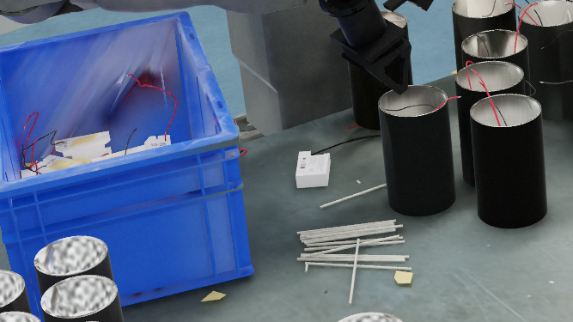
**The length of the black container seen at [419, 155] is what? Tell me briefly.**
around 0.18 m

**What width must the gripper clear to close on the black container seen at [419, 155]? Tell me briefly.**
The black container seen at [419, 155]: about 0.10 m.

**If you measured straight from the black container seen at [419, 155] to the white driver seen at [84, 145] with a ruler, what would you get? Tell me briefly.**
About 0.51 m.

